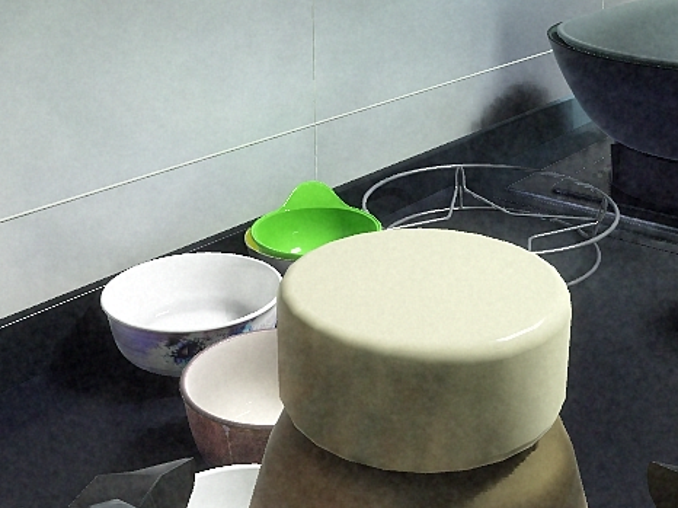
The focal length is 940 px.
1. to reach pixel (x=42, y=482) do the jaws go right? (Y/N)
N
2. If the hand keeps moving straight where it points, how far until the fingertips are level with pixel (x=42, y=482)? [centimeters] Number only.
33.2
3. Give the fingertip-relative position of pixel (x=44, y=489), gripper frame. [centimeters] Number only. Positive means right and up and forward.
(-20.5, -11.6, +32.5)
